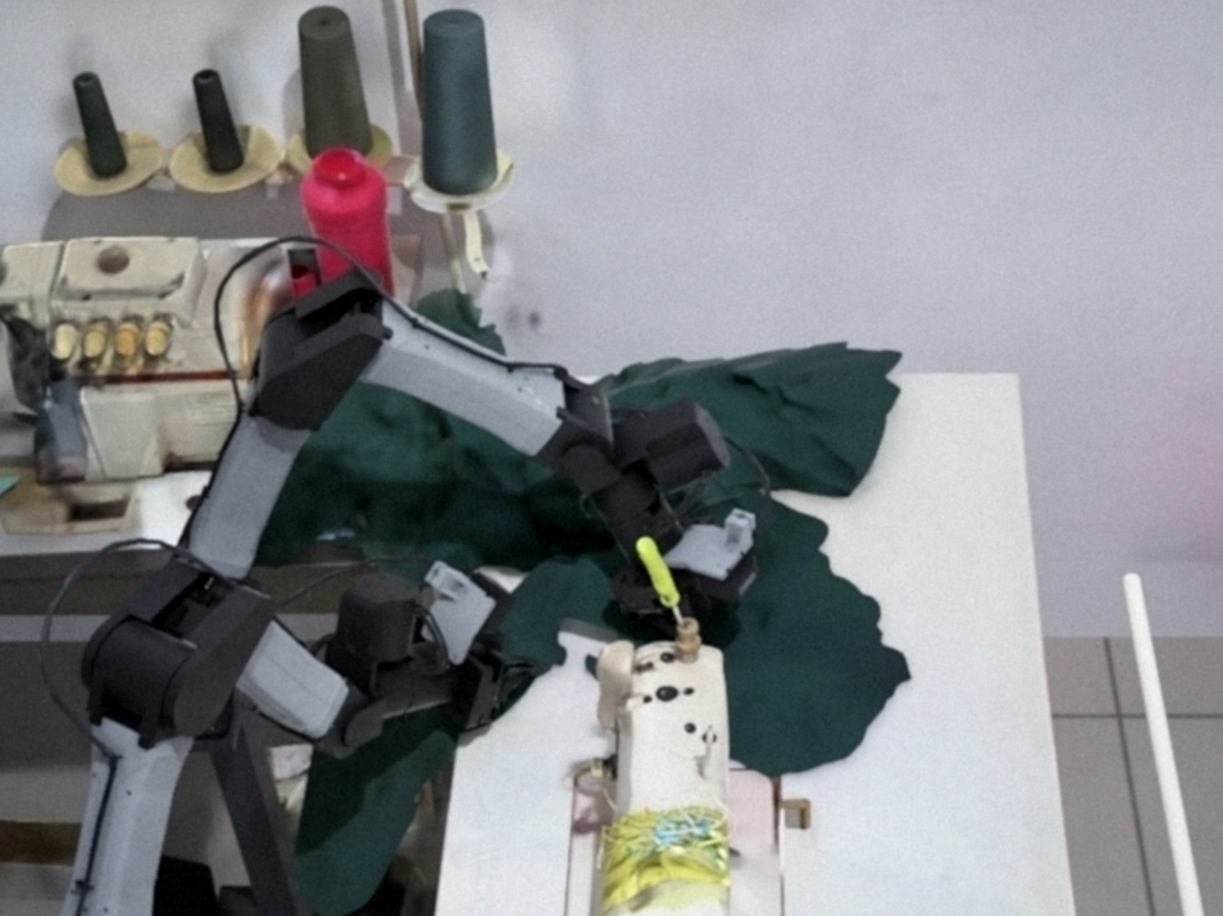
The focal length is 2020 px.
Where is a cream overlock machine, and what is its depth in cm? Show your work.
Pixel: (129, 332)
Edges: (21, 534), (150, 238)
Size in pixels = sqrt((150 - 21)^2 + (534 - 238)^2) = 323 px
Real size ≈ 33.7 cm
Distance from the camera = focal length * real size / size in pixels = 2020 * 33.7 / 323 = 210.8 cm
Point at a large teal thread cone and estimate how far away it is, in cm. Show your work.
Pixel: (463, 161)
Edges: (460, 9), (460, 195)
Size in pixels = 195 - 9 = 186 px
Real size ≈ 19.3 cm
Distance from the camera = focal length * real size / size in pixels = 2020 * 19.3 / 186 = 209.6 cm
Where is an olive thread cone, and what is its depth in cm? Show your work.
Pixel: (318, 28)
Edges: (301, 84), (361, 80)
Size in pixels = sqrt((361 - 301)^2 + (84 - 80)^2) = 60 px
Real size ≈ 6.5 cm
Distance from the camera = focal length * real size / size in pixels = 2020 * 6.5 / 60 = 218.8 cm
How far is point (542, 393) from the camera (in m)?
1.719
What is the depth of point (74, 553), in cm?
208.9
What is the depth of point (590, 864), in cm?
176.3
